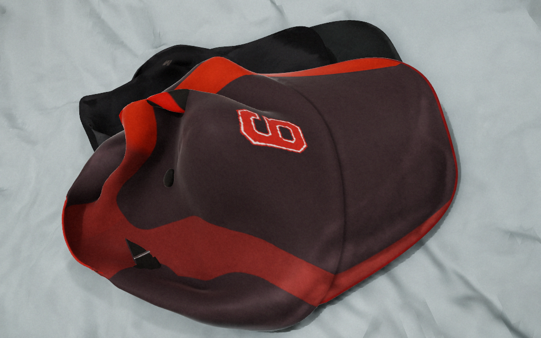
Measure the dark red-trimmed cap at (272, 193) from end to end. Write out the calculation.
Physical size ≈ 28.6 cm
Edge pixels: (67, 192), (454, 195)
Apparent size = √((454 - 67)² + (195 - 192)²) = 387 px
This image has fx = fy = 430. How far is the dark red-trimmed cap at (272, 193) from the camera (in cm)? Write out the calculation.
Depth = focal length · physical size / apparent size = 430 · 28.6 / 387 = 31.8 cm
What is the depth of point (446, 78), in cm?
34.2
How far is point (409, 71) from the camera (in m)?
0.322
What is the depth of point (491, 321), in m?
0.259
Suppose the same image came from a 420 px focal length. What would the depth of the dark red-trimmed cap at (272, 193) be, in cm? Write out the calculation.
Depth = focal length · physical size / apparent size = 420 · 28.6 / 387 = 31.0 cm
